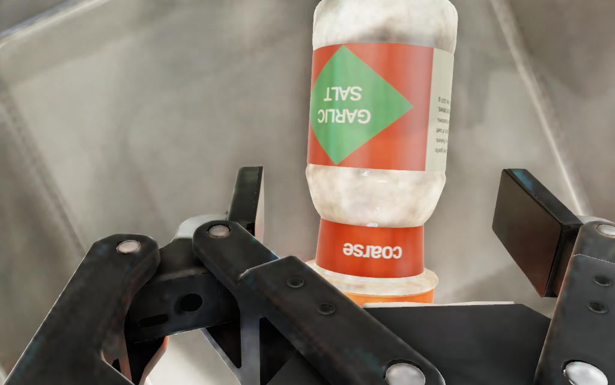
- what is distance of pixel (x=537, y=29) to the camera
A: 18.6 centimetres
B: 69.9 centimetres
C: 36.1 centimetres
- A
- What distance is pixel (x=190, y=309) from the camera at?
A: 21.0 centimetres
B: 11.7 centimetres
- B
- Let me check the distance from pixel (x=537, y=29) to pixel (x=71, y=120).
A: 16.6 centimetres
B: 36.4 centimetres
C: 11.2 centimetres
D: 24.6 centimetres
- A
- How far is pixel (x=515, y=308) from where the picture was taken?
A: 20.9 centimetres
B: 43.6 centimetres
C: 10.0 centimetres
- C
- Could you tell me how far apart pixel (x=414, y=137) and pixel (x=515, y=308) really are?
A: 6.5 centimetres
B: 4.1 centimetres
C: 2.6 centimetres
D: 1.6 centimetres
- A
- What depth would a depth sensor at the camera report for pixel (x=347, y=352)?
A: 4.5 centimetres
B: 2.6 centimetres
C: 1.5 centimetres
D: 7.8 centimetres
- D
- Along the viewing direction, how far away is pixel (x=414, y=137)?
A: 8.3 centimetres
B: 15.4 centimetres
C: 4.5 centimetres
D: 2.4 centimetres
- B
- distance from camera to pixel (x=523, y=124)?
A: 42.2 centimetres
B: 89.4 centimetres
C: 19.9 centimetres
- C
